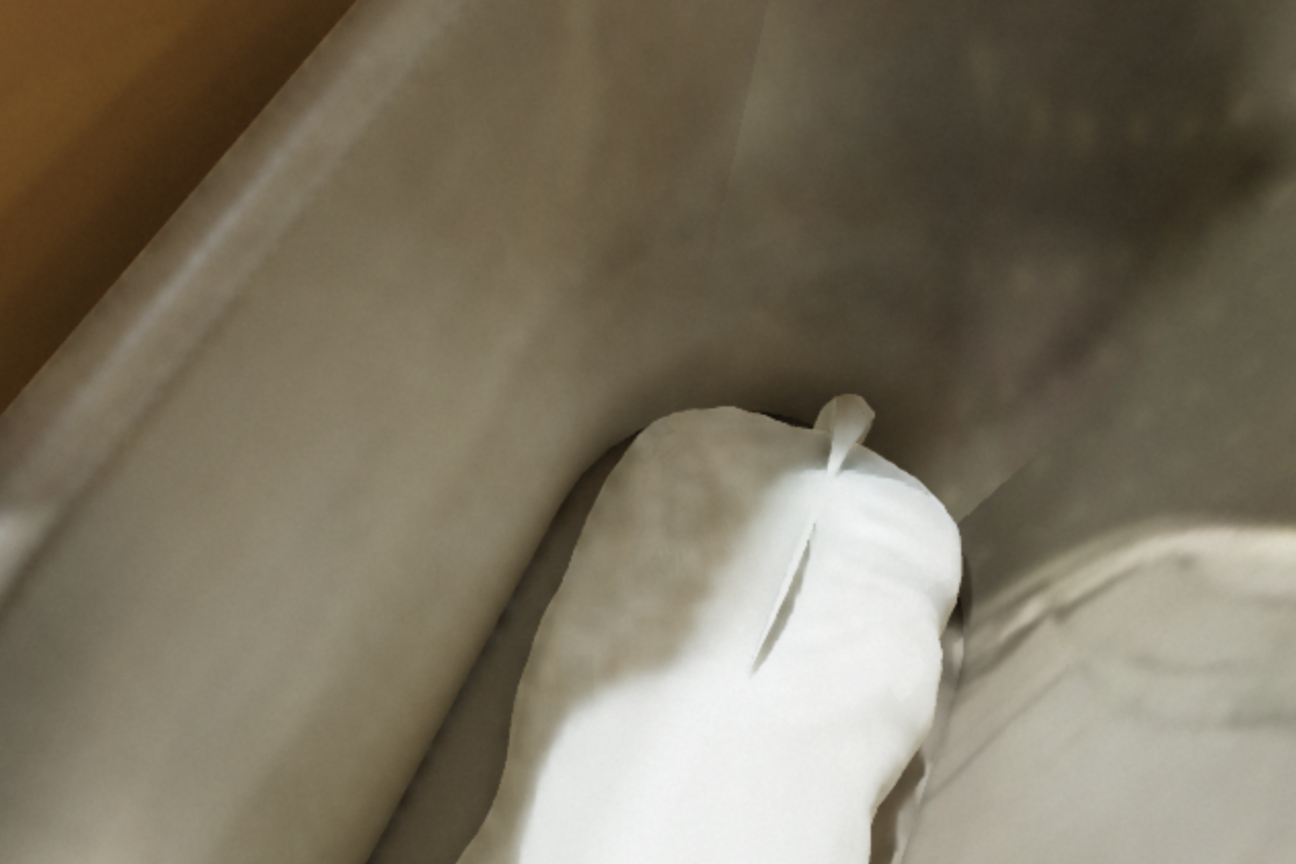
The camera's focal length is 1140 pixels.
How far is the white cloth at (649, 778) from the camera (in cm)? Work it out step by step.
True size ≈ 16.4 cm
Edges: (509, 730), (870, 854)
Size in pixels = √((870 − 509)² + (854 − 730)²) = 382 px
Depth = focal length × true size ÷ size in pixels = 1140 × 16.4 ÷ 382 = 48.9 cm
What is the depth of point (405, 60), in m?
0.285
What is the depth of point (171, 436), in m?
0.246
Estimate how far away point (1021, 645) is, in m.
0.565
